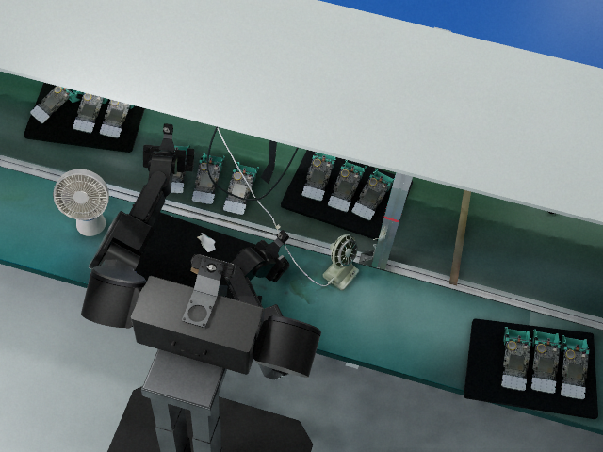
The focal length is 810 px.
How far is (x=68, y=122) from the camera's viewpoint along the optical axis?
102.34 inches

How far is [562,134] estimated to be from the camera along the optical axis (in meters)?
2.041

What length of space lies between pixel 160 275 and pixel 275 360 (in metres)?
0.743

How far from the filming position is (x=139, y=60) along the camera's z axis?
2072mm

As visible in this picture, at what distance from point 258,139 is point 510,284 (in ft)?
3.003

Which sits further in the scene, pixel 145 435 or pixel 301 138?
pixel 145 435

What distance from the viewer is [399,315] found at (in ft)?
7.601

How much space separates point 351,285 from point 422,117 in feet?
1.885

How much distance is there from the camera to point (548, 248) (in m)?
2.484

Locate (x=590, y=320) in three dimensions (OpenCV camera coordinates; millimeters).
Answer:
(841, 276, 2355)

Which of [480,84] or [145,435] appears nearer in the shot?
[480,84]

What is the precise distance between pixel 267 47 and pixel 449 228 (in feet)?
2.672

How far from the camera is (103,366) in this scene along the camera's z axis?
2.911 m

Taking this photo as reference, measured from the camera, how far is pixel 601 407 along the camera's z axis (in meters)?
2.208

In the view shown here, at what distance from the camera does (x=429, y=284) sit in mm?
2381

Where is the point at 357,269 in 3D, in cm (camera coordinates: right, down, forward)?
(16.5, 12.9, 237.8)

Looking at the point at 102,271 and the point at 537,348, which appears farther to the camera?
the point at 537,348
